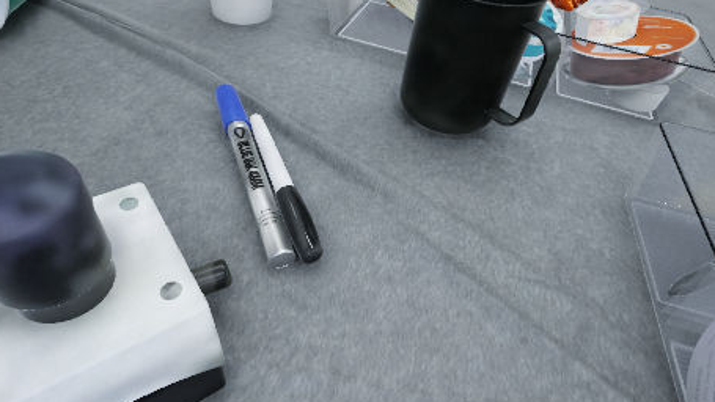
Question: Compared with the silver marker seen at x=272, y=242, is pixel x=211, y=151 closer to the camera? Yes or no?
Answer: no

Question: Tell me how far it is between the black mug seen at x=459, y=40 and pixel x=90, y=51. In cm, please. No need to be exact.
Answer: about 31 centimetres

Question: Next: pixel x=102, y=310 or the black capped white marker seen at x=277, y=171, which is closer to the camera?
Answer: pixel x=102, y=310

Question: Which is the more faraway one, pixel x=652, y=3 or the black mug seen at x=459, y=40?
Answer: pixel x=652, y=3

